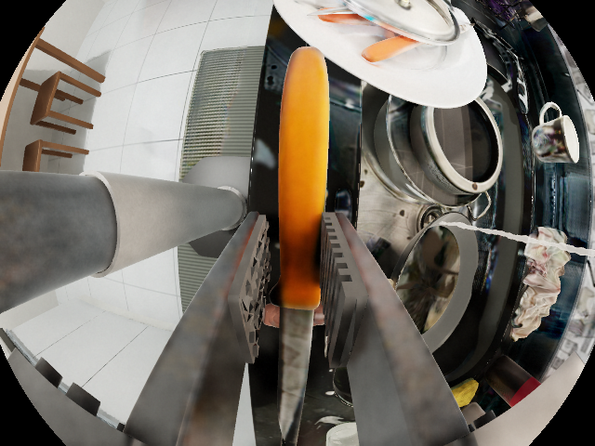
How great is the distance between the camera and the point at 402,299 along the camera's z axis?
12.21 inches

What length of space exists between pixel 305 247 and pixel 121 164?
1502 mm

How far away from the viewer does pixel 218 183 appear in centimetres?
102.3

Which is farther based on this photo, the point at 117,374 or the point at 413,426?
the point at 117,374

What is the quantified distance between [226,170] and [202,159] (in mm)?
148

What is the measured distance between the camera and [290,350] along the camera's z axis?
0.08 meters

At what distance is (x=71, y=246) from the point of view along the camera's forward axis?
16.1 cm

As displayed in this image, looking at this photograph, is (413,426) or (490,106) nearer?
(413,426)

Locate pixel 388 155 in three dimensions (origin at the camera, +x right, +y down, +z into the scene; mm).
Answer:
(134, -100, 299)

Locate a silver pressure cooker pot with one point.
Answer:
[456,168]

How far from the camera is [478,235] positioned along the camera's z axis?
1.152ft

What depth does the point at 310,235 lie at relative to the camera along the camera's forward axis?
69mm

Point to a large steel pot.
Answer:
[392, 136]

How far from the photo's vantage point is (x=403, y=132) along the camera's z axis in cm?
27.5

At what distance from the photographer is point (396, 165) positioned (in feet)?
0.94

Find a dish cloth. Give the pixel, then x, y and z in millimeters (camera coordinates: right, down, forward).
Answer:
(541, 267), at (385, 70, 189)

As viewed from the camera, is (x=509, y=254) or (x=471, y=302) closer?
(x=509, y=254)

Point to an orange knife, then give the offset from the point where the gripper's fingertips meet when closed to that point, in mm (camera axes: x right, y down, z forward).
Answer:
[304,68], offset (3, -64, -7)

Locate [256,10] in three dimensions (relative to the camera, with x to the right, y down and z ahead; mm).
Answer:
(-268, -1374, 944)

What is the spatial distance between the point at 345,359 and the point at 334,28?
23.3 cm

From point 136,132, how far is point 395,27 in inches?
56.72

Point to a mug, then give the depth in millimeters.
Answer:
[535, 141], 187 millimeters
